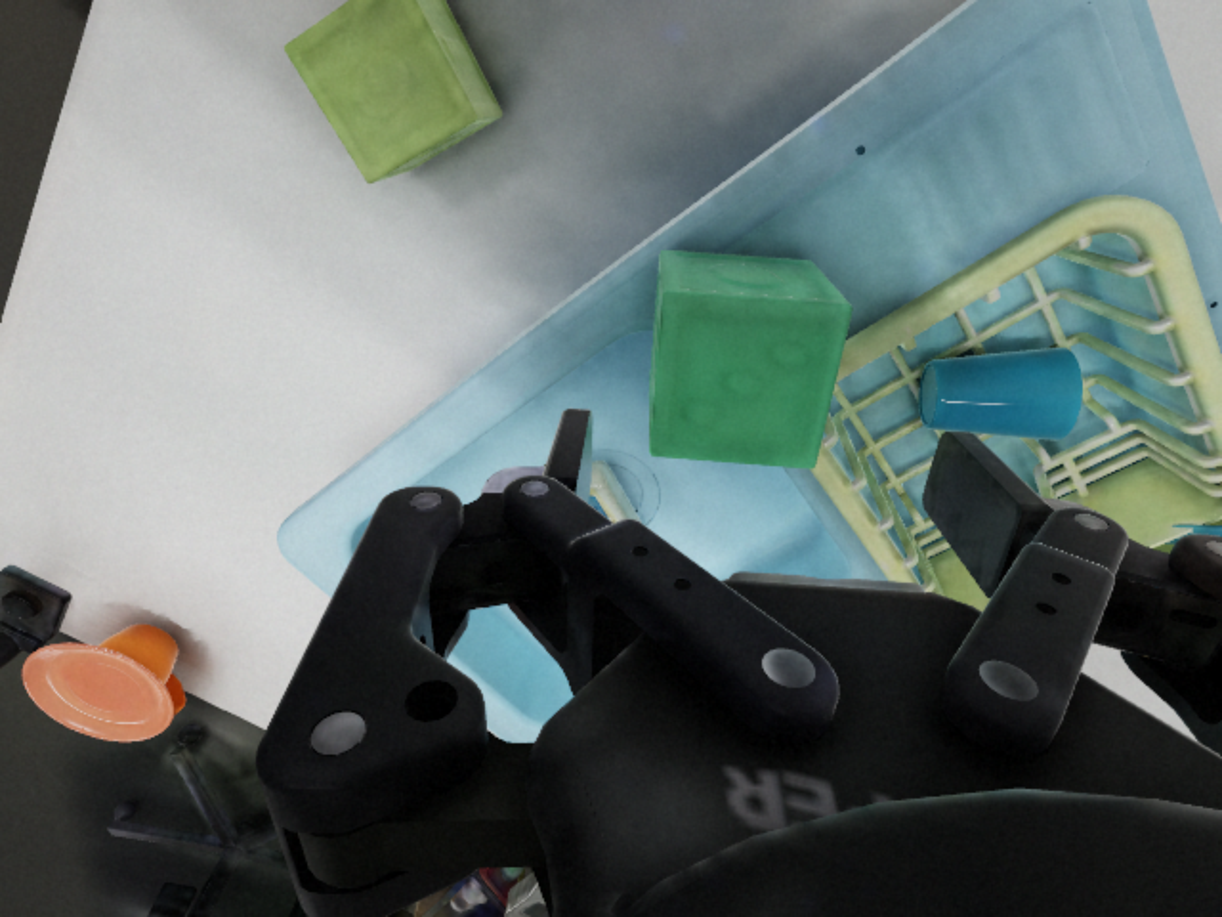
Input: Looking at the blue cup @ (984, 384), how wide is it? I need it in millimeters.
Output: My estimate is 35 mm.
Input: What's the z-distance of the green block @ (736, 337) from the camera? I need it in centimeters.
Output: I'd say 18.9 cm.
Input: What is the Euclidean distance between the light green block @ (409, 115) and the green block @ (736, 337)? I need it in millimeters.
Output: That's roughly 166 mm.
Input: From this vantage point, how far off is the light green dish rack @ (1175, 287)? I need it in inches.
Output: Depth: 8.6 in.
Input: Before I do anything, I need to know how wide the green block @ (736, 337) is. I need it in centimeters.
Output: It measures about 5.6 cm.
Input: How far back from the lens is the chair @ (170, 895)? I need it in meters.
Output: 1.417 m, roughly.
